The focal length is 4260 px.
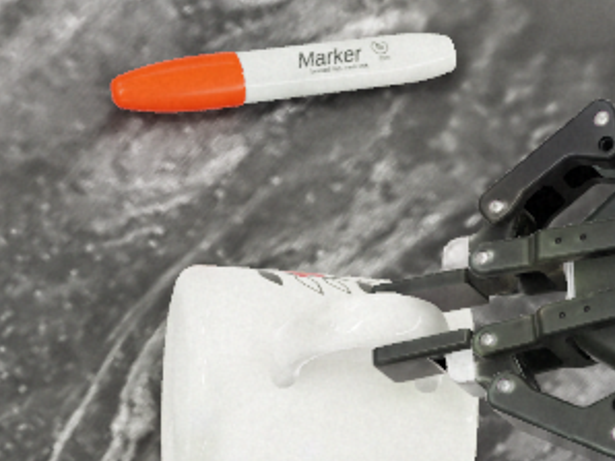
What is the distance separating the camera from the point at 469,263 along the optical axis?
4.819 feet

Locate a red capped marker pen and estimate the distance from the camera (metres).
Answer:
(294, 60), 1.652 metres

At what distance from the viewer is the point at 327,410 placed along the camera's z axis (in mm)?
1508

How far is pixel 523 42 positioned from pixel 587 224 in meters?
0.25

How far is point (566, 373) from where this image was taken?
1638 millimetres

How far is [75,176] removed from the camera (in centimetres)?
163.4

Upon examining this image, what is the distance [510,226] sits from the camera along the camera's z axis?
1.47 metres

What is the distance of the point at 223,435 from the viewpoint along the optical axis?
59.15 inches

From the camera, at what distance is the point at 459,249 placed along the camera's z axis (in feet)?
4.85

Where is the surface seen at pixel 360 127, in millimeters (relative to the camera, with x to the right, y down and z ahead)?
(21, -40, 1664)

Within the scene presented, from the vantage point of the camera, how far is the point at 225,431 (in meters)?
1.50

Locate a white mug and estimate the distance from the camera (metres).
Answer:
[296, 358], 1.488 metres

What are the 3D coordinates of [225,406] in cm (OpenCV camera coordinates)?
(-2.9, 6.2, 150.2)
